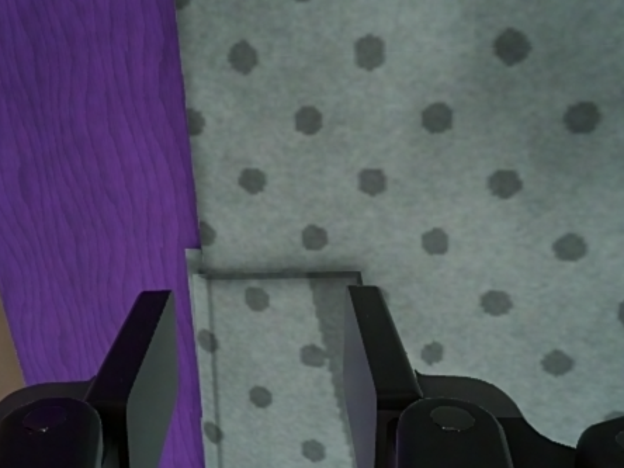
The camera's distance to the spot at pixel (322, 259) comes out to 20.0 cm.
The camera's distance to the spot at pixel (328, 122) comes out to 18.4 cm.
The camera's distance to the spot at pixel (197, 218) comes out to 21.0 cm.
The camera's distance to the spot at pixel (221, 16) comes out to 18.0 cm.
